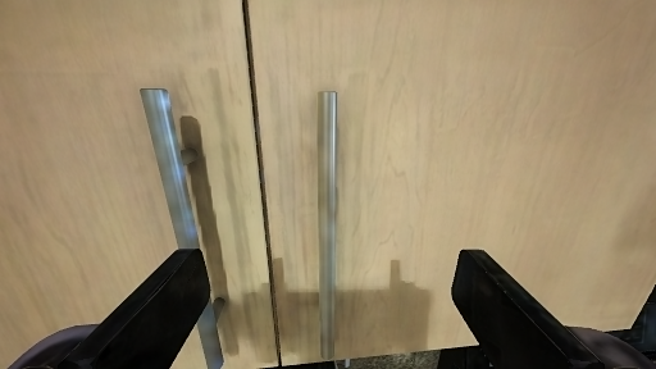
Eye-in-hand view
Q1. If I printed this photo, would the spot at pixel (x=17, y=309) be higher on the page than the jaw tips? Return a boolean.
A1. false

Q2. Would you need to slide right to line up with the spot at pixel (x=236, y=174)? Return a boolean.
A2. false

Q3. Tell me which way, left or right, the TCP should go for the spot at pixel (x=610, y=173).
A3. right

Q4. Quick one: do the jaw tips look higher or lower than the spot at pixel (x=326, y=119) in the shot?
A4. lower

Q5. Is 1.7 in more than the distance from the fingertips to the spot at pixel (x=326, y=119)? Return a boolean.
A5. false

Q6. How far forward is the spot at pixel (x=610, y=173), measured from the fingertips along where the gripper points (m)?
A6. 0.113 m

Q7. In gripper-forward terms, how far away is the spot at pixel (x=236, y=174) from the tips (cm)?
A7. 8.1 cm

